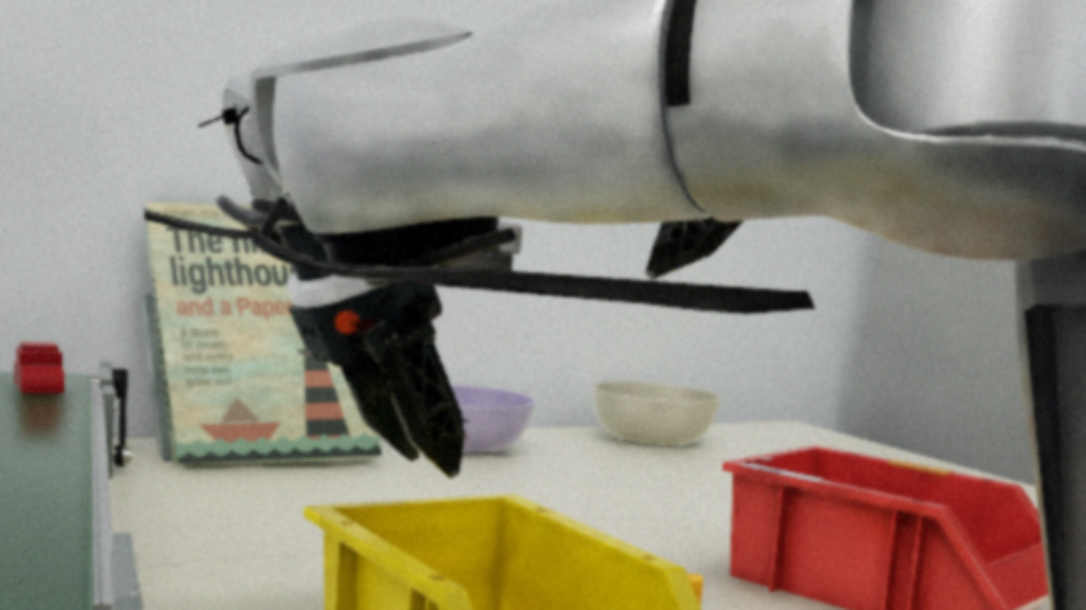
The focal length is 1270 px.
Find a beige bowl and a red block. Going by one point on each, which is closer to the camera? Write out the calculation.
Beige bowl: pixel (683, 420), depth ≈ 123.6 cm
Red block: pixel (47, 360), depth ≈ 96.2 cm
Depths: 96.2 < 123.6
Closer to the camera: red block
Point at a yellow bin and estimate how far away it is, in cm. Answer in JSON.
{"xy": [432, 598], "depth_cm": 49.7}
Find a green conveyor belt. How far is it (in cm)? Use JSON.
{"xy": [11, 594], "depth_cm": 48.9}
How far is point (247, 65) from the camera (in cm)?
115.1
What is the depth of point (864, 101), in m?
0.288
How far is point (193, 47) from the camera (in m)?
1.125
